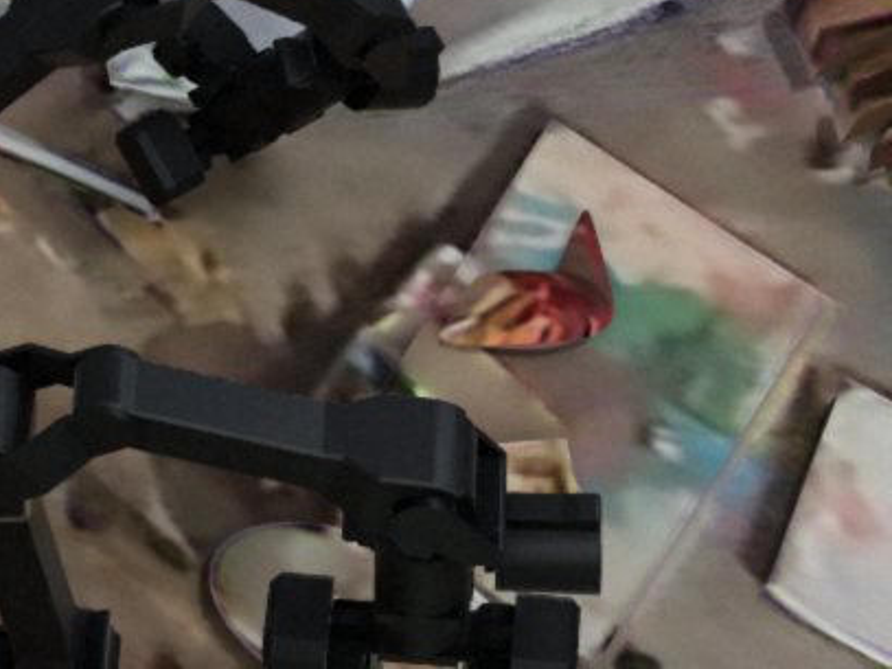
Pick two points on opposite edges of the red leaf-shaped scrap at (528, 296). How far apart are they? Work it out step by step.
Actual size ≈ 7.2 cm
Edges: (512, 269), (560, 346)
Apparent size = sqrt((560 - 512)^2 + (346 - 269)^2) = 91 px
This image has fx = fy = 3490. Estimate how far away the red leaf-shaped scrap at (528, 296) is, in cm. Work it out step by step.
Distance = focal length * actual size / apparent size = 3490 * 7.2 / 91 = 276.1 cm
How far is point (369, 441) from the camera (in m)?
1.943
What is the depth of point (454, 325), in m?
2.608
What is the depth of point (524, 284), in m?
2.638
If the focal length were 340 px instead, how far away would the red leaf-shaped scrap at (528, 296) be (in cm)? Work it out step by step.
Distance = focal length * actual size / apparent size = 340 * 7.2 / 91 = 26.9 cm
